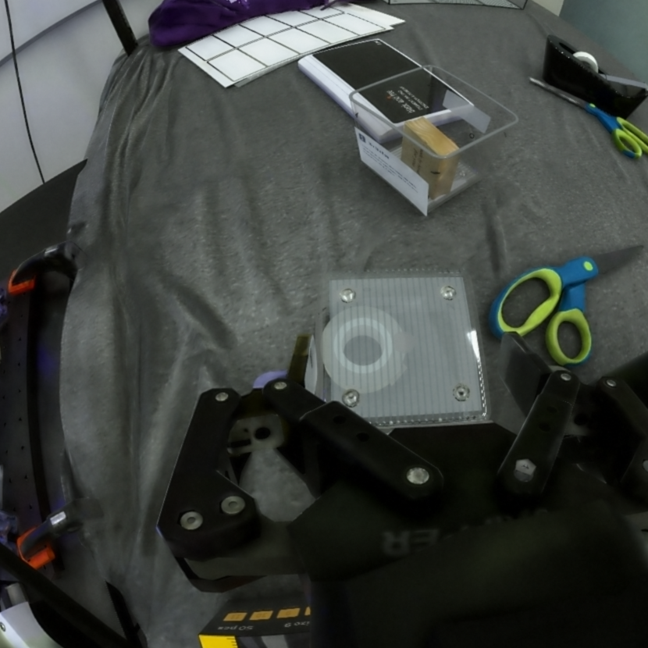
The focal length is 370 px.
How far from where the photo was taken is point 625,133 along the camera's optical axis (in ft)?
1.033

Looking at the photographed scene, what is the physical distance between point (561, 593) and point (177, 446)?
24.7cm

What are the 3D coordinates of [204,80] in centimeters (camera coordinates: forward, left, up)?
(40.9, 16.7, 33.2)

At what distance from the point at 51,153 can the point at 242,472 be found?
99.8cm

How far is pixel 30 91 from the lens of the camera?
51.5 centimetres

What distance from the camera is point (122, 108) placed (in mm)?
396

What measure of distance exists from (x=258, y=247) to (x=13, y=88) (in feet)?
2.655

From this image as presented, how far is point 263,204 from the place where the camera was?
1.010ft

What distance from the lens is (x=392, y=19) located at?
0.450 metres

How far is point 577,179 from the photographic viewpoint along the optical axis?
298mm

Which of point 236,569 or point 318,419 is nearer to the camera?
point 236,569

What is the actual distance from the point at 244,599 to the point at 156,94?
56.9 centimetres

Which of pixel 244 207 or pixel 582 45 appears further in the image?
pixel 582 45

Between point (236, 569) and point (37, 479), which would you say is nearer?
point (236, 569)

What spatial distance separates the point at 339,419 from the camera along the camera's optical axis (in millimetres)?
92

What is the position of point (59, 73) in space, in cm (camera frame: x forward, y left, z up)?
(52.0, 57.6, 54.2)

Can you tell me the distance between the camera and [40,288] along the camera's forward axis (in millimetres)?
301

